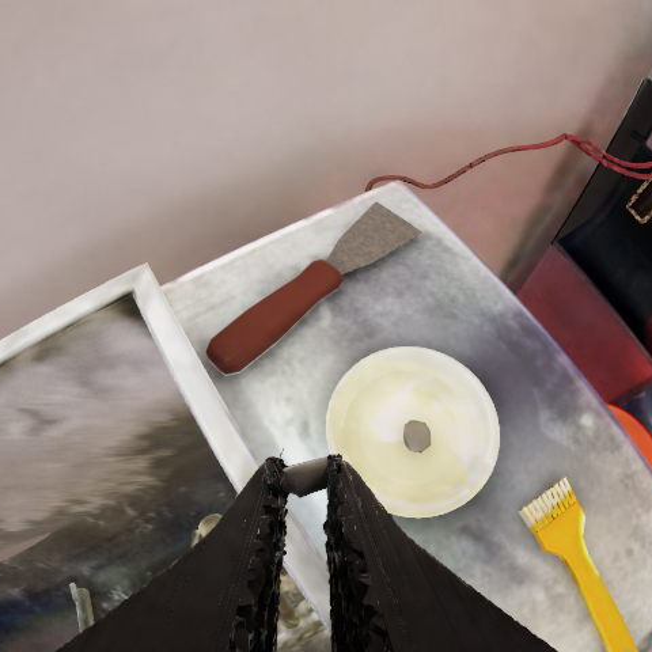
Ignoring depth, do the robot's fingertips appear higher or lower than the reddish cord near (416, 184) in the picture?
lower
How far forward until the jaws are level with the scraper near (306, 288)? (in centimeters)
14.8 cm
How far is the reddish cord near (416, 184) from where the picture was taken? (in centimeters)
35.6 cm
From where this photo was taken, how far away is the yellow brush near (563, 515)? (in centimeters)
17.7 cm
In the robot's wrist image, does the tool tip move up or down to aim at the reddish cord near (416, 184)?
up
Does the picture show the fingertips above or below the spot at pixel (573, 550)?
above
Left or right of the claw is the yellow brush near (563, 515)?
right
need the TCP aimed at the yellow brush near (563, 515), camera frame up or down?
down
